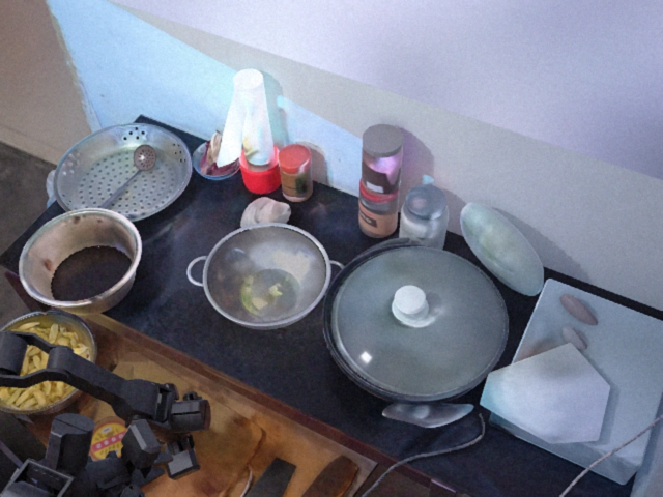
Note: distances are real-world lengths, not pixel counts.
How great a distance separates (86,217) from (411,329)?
2.385 ft

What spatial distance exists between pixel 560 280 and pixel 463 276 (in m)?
0.26

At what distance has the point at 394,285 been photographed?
4.526 feet

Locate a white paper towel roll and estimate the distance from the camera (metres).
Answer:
(248, 107), 1.509 metres

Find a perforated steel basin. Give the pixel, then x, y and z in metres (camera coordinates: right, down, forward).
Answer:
(112,166), at (-0.518, -0.195, 1.752)

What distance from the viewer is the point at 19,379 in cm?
116.1

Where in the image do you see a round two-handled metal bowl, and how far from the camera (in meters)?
(230, 278), 1.517 meters

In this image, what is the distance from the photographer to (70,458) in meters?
1.02

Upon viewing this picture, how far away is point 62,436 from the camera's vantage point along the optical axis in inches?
39.23

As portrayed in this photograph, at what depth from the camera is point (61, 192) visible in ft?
5.45

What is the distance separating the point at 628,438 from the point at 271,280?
727 mm

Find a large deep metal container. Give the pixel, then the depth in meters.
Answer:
[70, 260], 1.582 meters

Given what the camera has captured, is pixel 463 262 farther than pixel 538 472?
Yes

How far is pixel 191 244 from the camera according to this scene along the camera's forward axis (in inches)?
63.35

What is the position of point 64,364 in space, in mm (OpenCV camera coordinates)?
(-428, 187, 1189)

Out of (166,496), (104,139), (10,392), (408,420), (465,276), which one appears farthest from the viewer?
(104,139)

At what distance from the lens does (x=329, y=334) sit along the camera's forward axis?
1.36 meters

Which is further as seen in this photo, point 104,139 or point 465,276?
point 104,139

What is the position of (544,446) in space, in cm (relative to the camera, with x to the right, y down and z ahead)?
(37.5, 35.0, 130.7)

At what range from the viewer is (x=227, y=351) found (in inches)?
57.13

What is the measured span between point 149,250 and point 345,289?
466 mm
